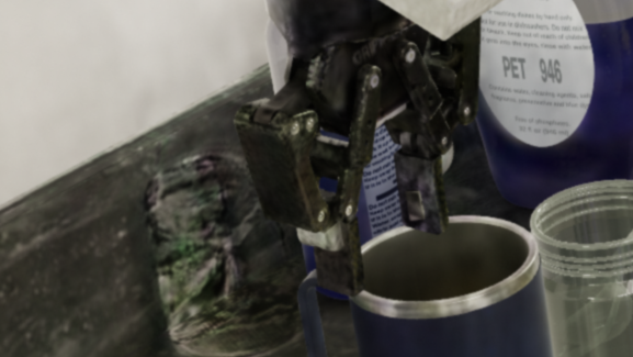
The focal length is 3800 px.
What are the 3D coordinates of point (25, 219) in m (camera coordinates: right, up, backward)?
(-0.142, -0.020, -1.857)

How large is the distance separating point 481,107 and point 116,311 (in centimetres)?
22.7

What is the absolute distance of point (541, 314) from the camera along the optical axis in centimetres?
173.2

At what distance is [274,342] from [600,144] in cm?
20.0

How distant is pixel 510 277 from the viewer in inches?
67.29

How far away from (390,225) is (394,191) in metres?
0.018

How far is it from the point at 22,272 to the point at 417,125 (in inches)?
11.32

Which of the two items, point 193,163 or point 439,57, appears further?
point 193,163

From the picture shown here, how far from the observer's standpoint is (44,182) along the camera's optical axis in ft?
6.184

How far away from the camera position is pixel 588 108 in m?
1.950

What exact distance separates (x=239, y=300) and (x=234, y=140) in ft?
0.273

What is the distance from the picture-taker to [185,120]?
6.327 feet

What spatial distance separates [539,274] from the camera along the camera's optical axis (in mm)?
1728

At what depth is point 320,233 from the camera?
5.324 ft

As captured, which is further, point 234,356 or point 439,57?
point 234,356

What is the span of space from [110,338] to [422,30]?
34.4 centimetres

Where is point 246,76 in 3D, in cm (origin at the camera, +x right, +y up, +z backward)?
(-3.6, 5.3, -196.8)

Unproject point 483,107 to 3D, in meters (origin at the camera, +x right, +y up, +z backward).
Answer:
(0.087, 0.037, -1.988)

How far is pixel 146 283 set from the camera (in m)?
1.923

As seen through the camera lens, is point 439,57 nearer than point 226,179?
Yes

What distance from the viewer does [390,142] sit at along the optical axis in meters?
1.909
